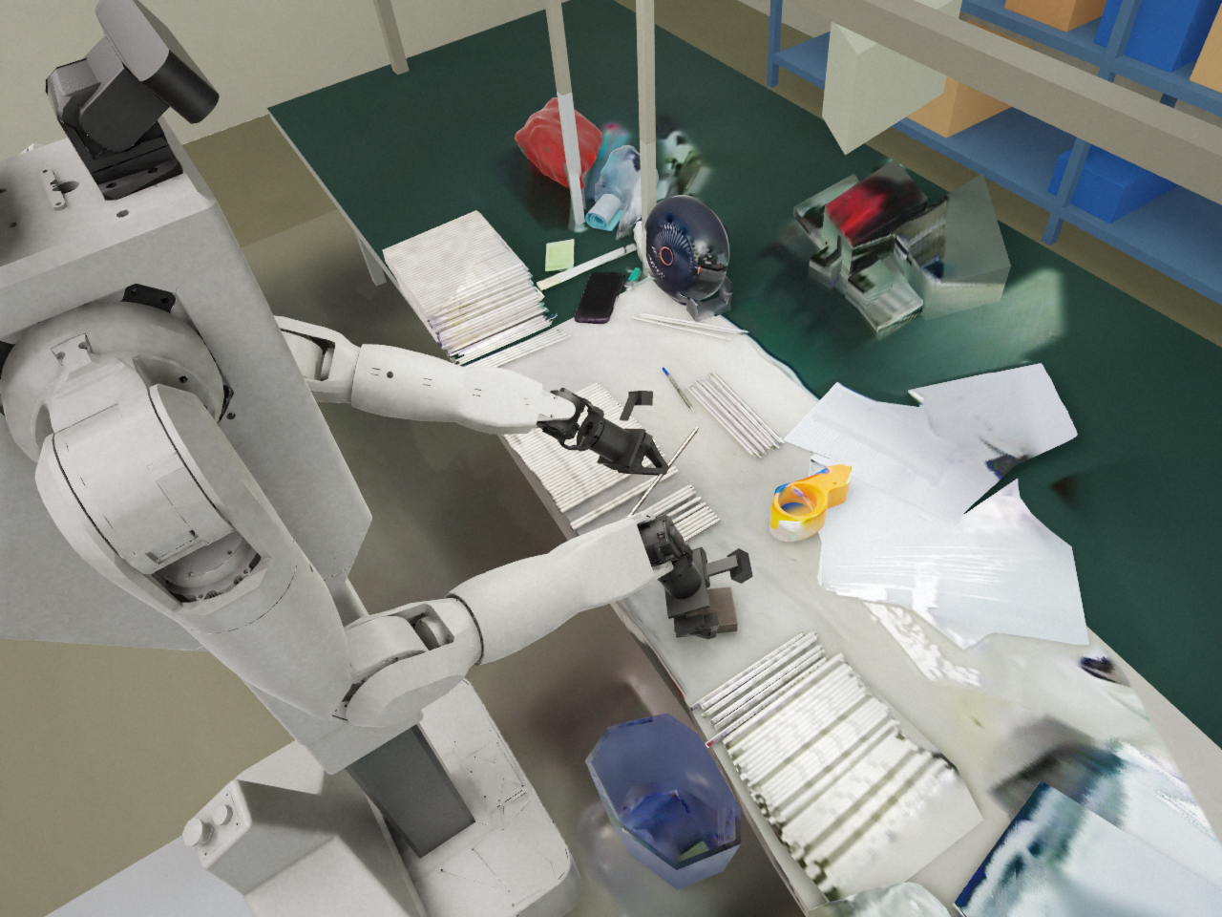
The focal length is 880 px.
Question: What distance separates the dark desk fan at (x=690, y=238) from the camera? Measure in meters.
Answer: 1.78 meters

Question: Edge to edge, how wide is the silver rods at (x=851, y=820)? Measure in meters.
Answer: 0.25 meters

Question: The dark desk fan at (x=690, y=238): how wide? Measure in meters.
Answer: 0.22 meters

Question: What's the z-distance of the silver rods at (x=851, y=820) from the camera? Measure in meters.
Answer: 1.18 meters

